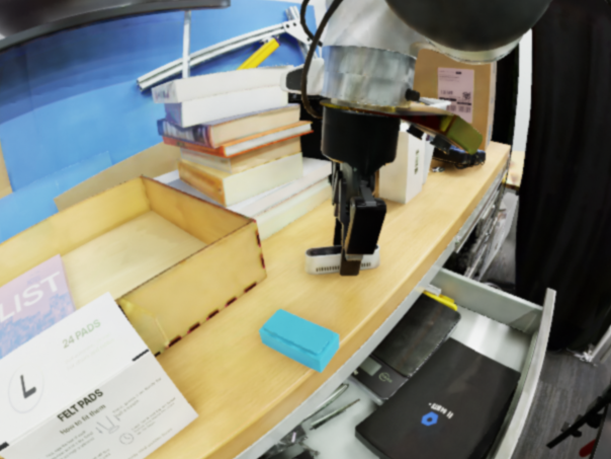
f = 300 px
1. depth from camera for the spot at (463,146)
22.2 cm
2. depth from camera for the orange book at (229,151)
35.2 cm
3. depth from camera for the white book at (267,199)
41.7 cm
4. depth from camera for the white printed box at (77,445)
11.0 cm
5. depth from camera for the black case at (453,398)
28.6 cm
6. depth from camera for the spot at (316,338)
23.2 cm
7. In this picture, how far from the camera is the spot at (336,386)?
28.0 cm
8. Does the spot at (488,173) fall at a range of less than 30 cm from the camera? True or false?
false
